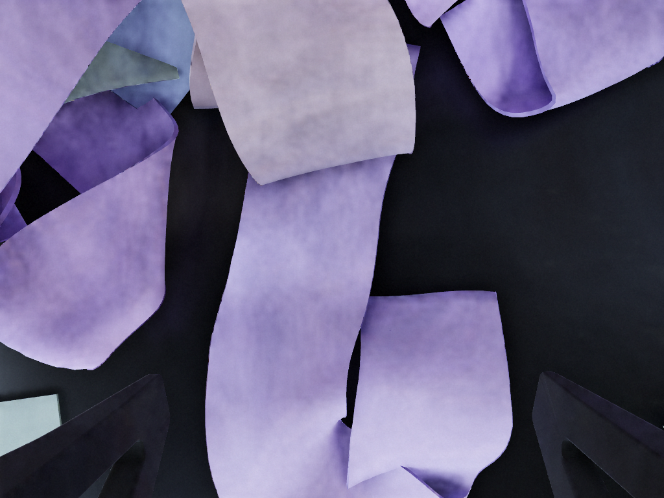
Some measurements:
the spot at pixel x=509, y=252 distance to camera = 0.16 m
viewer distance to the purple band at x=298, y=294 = 0.14 m
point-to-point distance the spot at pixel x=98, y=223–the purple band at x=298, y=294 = 0.06 m
